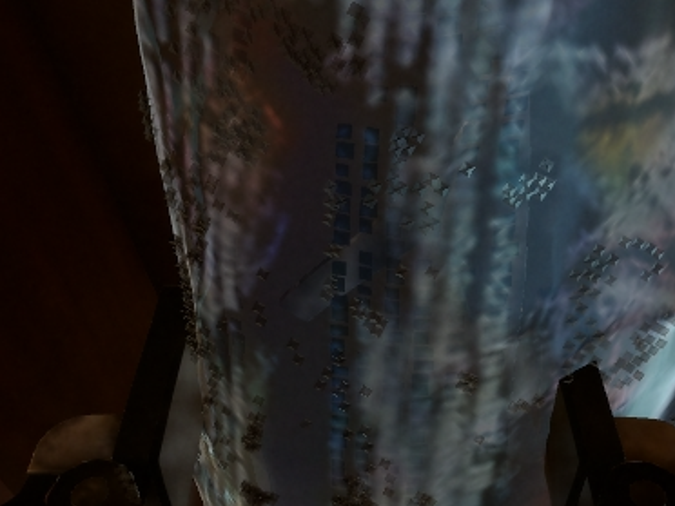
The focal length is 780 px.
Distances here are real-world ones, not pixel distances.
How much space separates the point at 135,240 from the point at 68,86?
0.048 meters

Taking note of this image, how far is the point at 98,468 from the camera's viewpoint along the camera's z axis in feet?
0.355

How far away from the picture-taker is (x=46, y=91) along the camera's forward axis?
17.6cm

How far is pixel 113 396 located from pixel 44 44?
8.2cm

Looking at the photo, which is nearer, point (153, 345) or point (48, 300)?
point (153, 345)

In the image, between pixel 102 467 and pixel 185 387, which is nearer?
pixel 102 467

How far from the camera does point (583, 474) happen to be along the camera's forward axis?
0.366 ft

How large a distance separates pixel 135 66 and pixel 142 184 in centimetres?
3.4

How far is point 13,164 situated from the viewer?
15.6 cm

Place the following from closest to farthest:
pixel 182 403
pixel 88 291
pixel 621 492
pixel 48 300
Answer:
pixel 621 492, pixel 182 403, pixel 48 300, pixel 88 291

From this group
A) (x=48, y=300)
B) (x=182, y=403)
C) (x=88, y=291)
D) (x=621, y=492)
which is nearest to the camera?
(x=621, y=492)

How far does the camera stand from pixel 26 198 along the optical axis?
0.520 ft

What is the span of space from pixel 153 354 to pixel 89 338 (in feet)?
0.188

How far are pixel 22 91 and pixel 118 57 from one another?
26mm

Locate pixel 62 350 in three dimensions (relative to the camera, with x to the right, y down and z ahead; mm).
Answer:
(-57, 20, 163)

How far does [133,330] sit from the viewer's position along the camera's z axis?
206mm

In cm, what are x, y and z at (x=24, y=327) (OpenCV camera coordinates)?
(-5.9, 1.4, 14.9)

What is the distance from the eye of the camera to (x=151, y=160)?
0.201 m

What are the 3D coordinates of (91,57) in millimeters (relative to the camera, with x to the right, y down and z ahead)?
(-57, -45, 182)

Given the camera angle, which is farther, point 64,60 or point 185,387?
point 64,60

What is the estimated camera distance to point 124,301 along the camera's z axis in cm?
20.3

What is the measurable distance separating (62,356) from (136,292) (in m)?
0.052

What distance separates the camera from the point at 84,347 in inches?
6.84
